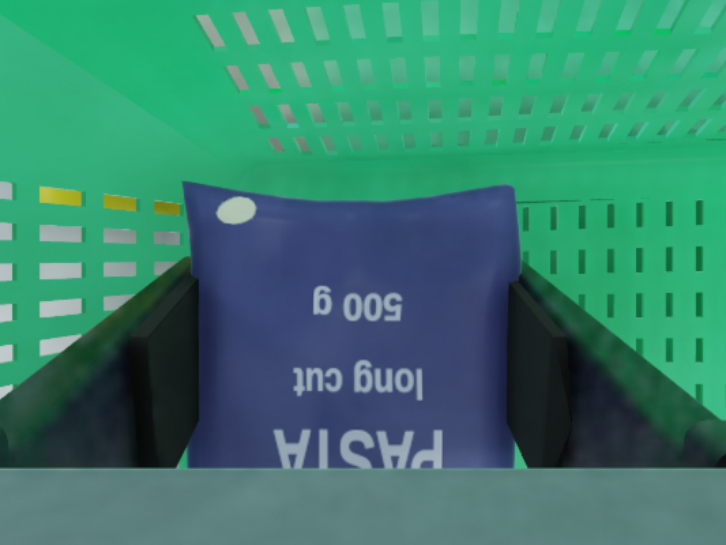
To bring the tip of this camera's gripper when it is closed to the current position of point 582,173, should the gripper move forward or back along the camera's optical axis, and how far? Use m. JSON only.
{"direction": "forward", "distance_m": 0.031}

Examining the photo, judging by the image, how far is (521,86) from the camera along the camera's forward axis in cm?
15.2

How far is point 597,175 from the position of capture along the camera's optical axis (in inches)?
7.48

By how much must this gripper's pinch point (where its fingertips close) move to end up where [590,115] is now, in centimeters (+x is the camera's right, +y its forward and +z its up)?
(5.7, 0.7, 4.9)

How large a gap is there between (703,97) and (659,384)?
0.095 meters

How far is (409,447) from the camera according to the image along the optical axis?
14.0 cm

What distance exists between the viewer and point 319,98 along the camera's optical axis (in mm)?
160

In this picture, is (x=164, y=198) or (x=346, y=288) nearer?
(x=346, y=288)

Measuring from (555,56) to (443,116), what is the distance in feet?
0.114

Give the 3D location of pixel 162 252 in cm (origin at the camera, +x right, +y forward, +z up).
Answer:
(-5.0, 17.2, 0.5)

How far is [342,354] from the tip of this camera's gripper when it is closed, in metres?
0.021

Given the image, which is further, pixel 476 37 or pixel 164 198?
pixel 164 198

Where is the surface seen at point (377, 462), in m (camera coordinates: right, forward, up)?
(0.003, 0.140, -0.038)

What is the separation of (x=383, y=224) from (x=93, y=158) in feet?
0.210

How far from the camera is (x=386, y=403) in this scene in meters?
0.140

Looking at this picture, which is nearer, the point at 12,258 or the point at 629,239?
the point at 12,258

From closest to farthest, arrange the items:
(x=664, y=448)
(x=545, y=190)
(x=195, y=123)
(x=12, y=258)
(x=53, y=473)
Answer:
(x=53, y=473), (x=664, y=448), (x=12, y=258), (x=195, y=123), (x=545, y=190)

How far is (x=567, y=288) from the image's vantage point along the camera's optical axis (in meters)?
0.191

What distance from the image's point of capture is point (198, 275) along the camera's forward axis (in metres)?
0.140

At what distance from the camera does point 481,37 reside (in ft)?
0.439

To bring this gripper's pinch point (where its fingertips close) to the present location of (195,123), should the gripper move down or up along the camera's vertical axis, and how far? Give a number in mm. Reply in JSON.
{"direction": "up", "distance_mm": 48}

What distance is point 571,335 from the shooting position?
0.349 ft

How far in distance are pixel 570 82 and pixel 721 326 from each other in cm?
8.4

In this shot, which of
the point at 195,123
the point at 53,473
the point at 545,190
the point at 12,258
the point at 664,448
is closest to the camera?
the point at 53,473

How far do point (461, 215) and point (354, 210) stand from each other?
0.021 metres

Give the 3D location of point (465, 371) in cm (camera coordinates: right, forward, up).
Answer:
(2.1, 14.0, -2.0)
